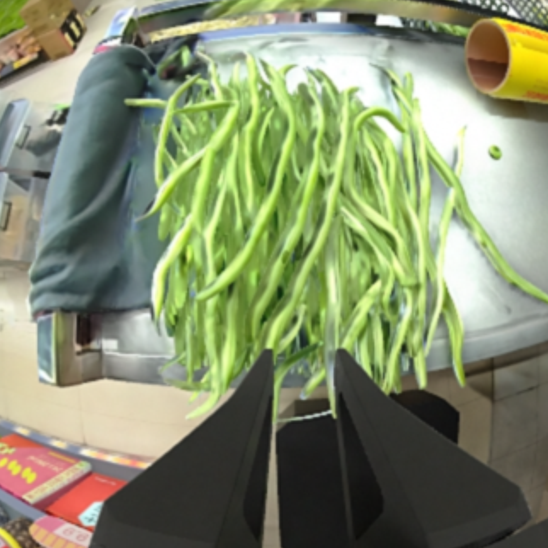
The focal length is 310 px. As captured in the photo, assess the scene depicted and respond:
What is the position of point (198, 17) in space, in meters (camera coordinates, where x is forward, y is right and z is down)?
(0.254, -0.090, -0.277)

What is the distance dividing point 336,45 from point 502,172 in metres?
0.23

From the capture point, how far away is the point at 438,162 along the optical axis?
0.22 m

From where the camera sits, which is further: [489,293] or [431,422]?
[431,422]

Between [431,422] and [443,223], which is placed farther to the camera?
[431,422]

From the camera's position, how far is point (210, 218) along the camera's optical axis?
7.17 inches

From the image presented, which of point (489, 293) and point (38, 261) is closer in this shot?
point (38, 261)

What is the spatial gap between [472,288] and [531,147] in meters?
0.19

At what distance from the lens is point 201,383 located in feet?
0.64

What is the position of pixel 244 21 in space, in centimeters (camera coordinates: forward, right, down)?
(54.2, -7.8, -56.8)

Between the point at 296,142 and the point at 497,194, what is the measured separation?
19.7 centimetres

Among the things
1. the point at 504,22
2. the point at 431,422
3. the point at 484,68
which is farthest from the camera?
the point at 431,422

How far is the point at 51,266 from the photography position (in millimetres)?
189

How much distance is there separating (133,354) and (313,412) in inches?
31.37

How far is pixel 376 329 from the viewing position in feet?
0.66

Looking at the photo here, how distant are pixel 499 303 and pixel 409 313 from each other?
0.11 metres

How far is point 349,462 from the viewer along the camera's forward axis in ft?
0.26

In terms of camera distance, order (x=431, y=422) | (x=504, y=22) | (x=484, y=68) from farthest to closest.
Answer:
(x=431, y=422)
(x=484, y=68)
(x=504, y=22)

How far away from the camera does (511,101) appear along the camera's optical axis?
0.822ft

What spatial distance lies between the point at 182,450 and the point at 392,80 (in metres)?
0.32

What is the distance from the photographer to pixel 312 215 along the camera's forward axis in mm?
211

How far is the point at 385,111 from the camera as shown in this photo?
8.67 inches

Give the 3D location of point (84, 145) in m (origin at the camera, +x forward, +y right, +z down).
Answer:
(0.206, -0.156, -0.098)
